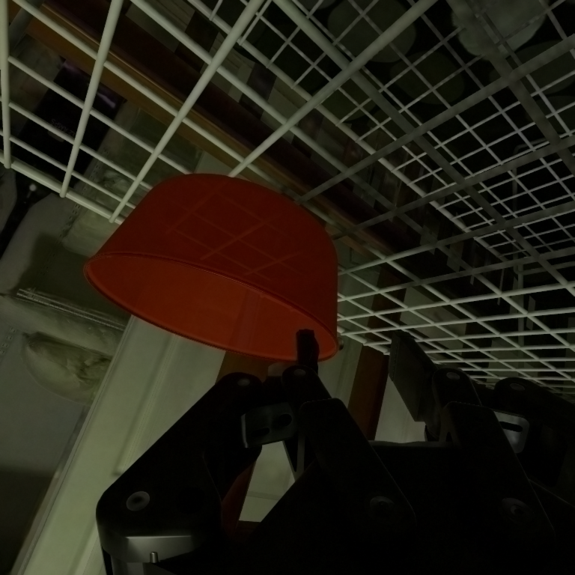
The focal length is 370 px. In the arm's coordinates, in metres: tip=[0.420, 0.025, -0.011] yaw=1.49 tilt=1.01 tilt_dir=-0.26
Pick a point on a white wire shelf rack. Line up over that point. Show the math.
White wire shelf rack: pixel (415, 63)
Going straight down, the gripper lands at: (371, 265)
Gap right in the image ≈ 0.001 m
Gap up in the image ≈ -0.043 m (measured in the arm's xy plane; from this camera angle, the point appears above the landing spot)
Image right, in the arm's axes = (cos(yaw), sin(yaw)) = (cos(1.49), sin(1.49)) = (0.081, 0.997)
Image up, in the arm's axes = (-sin(yaw), cos(yaw)) = (-0.997, 0.081)
Move = gap right × image right + gap up × image up = 0.001 × (0.081, 0.997) + (-0.043) × (-0.997, 0.081) = (0.043, -0.002) m
New position = tip + move = (0.420, 0.025) + (0.043, -0.002) = (0.463, 0.023) m
Distance to move = √(0.043² + (-0.002)²) = 0.043 m
Lined up already (within 0.02 m)? 0.043 ≥ 0.02, so no
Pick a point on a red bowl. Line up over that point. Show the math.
Red bowl: pixel (223, 288)
Going straight down, the gripper lands at: (371, 265)
Gap right in the image ≈ -0.079 m
Gap up in the image ≈ -0.057 m
Image right, in the arm's axes = (cos(yaw), sin(yaw)) = (cos(1.49), sin(1.49)) = (0.081, 0.997)
Image up, in the arm's axes = (-sin(yaw), cos(yaw)) = (-0.997, 0.081)
Move = gap right × image right + gap up × image up = -0.079 × (0.081, 0.997) + (-0.057) × (-0.997, 0.081) = (0.050, -0.083) m
New position = tip + move = (0.420, 0.025) + (0.050, -0.083) = (0.470, -0.058) m
Distance to move = √(0.050² + (-0.083)²) = 0.097 m
Lined up already (within 0.02 m)? 0.097 ≥ 0.02, so no
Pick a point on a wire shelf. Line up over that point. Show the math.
Wire shelf: pixel (15, 29)
Going straight down, the gripper lands at: (371, 265)
Gap right in the image ≈ -0.207 m
Gap up in the image ≈ 0.025 m
Image right, in the arm's axes = (cos(yaw), sin(yaw)) = (cos(1.49), sin(1.49)) = (0.081, 0.997)
Image up, in the arm's axes = (-sin(yaw), cos(yaw)) = (-0.997, 0.081)
Move = gap right × image right + gap up × image up = -0.207 × (0.081, 0.997) + 0.025 × (-0.997, 0.081) = (-0.042, -0.204) m
New position = tip + move = (0.420, 0.025) + (-0.042, -0.204) = (0.378, -0.179) m
Distance to move = √((-0.042)² + (-0.204)²) = 0.208 m
Lined up already (within 0.02 m)? 0.208 ≥ 0.02, so no
